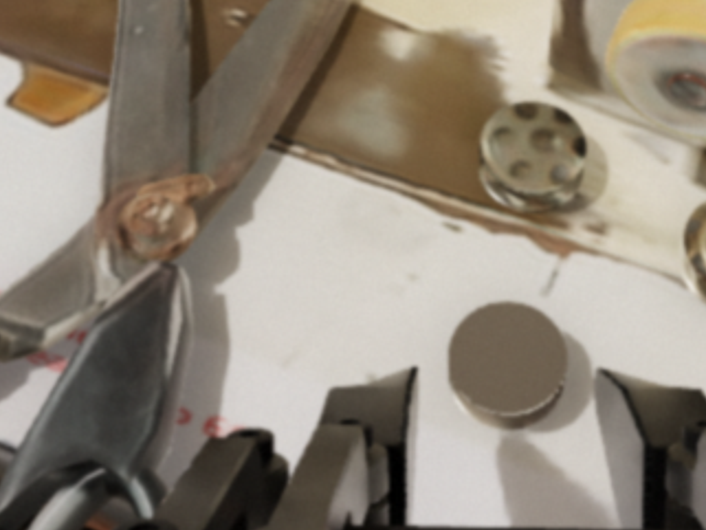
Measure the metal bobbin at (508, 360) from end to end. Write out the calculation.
Physical span: about 2.6 cm
Edge pixels: (508, 301), (508, 431)
Apparent span = 431 - 301 = 130 px
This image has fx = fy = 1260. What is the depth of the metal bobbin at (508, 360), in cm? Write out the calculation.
Distance from the camera = focal length * physical span / apparent span = 1260 * 2.6 / 130 = 25.2 cm
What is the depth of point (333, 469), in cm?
14.1
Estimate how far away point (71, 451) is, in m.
0.241
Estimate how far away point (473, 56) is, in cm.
31.1
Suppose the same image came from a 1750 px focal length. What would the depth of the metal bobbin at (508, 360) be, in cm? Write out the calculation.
Distance from the camera = focal length * physical span / apparent span = 1750 * 2.6 / 130 = 35.0 cm
